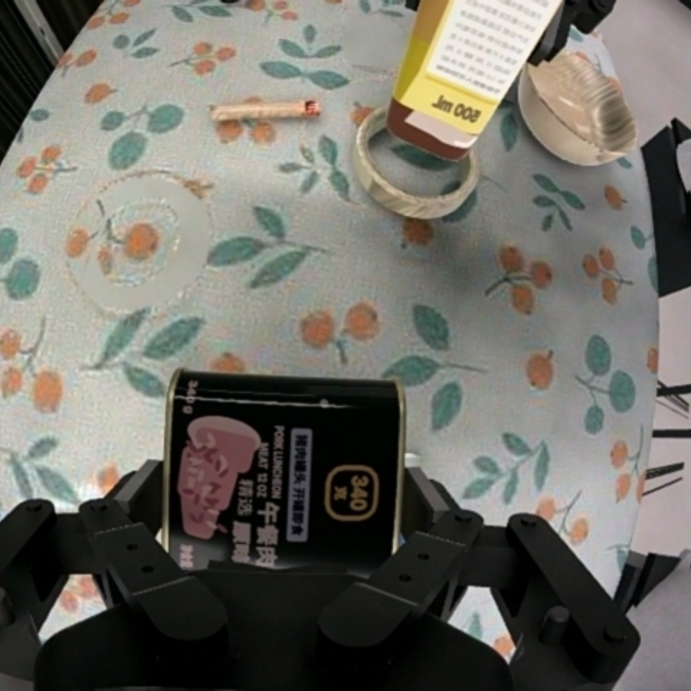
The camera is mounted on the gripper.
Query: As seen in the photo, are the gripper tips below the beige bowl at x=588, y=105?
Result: Yep
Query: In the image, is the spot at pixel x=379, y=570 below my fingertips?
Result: Yep
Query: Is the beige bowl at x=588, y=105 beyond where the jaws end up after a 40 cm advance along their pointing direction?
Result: Nope
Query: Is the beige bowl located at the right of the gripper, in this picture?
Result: Yep
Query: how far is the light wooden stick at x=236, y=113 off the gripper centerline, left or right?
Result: 3.8 cm left
